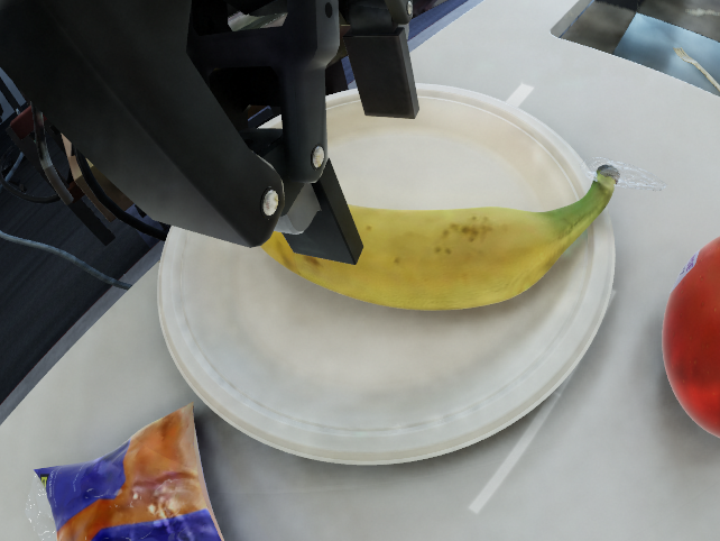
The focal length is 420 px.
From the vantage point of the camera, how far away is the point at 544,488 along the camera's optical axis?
0.439 feet

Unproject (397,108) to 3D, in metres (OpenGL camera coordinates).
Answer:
(0.014, 0.061, -0.150)

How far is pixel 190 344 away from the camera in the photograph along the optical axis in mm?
173

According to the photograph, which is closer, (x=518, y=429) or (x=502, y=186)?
(x=518, y=429)

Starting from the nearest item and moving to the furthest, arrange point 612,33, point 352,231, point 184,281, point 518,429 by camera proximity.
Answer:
1. point 352,231
2. point 518,429
3. point 184,281
4. point 612,33

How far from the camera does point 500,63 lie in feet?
0.914

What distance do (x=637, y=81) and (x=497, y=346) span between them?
0.776 ft

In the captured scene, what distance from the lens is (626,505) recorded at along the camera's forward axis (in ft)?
0.395

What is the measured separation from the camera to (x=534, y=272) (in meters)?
0.158

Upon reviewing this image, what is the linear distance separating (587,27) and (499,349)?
0.424m

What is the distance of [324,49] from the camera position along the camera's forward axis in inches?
2.76

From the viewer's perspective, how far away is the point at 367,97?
5.93 inches

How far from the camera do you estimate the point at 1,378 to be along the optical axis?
1290mm

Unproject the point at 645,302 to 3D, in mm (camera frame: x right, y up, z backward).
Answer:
(130, -19, -161)

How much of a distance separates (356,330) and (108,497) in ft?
0.425

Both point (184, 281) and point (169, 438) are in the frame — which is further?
point (184, 281)

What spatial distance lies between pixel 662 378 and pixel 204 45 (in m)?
0.198
